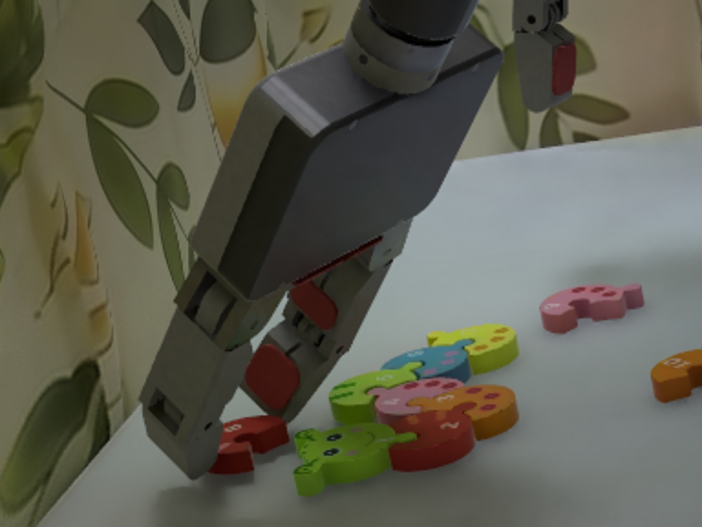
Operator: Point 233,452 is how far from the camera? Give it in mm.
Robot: Maybe 1086mm.
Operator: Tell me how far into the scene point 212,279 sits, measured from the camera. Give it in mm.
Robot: Maybe 995mm.
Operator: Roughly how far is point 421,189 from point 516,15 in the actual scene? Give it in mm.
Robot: Somewhere around 274mm.
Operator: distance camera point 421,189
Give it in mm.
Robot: Close to 1028mm.
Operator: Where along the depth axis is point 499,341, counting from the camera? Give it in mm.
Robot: Depth: 1178mm.
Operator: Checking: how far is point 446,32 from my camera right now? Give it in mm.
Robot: 903mm, roughly.
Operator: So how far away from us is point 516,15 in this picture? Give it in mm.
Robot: 1268mm from the camera.
